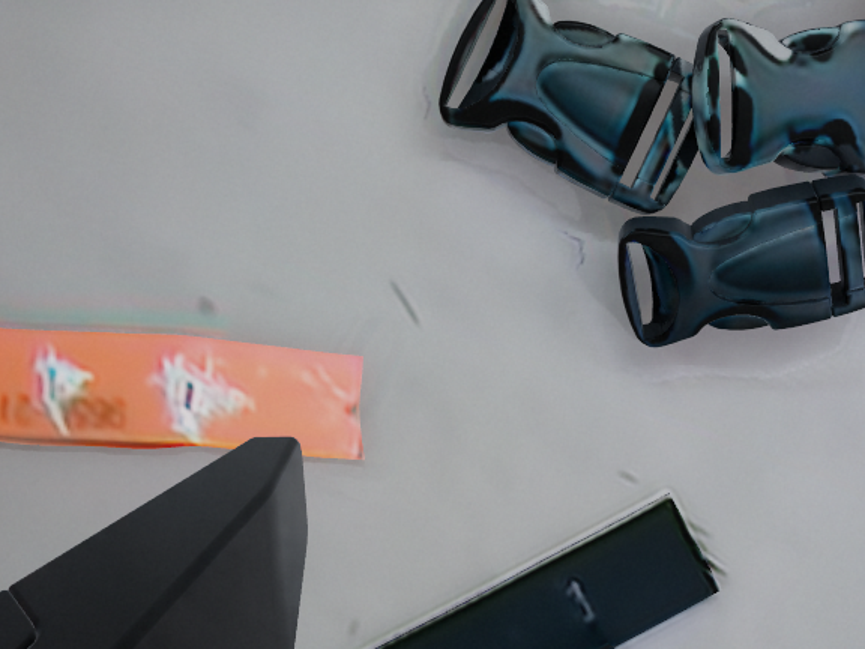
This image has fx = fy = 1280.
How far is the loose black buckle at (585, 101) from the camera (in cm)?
22.9
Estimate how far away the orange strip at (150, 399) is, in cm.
23.4
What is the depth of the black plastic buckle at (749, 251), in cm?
22.3
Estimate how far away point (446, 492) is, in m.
0.239
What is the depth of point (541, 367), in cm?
23.8
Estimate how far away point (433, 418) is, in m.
0.238
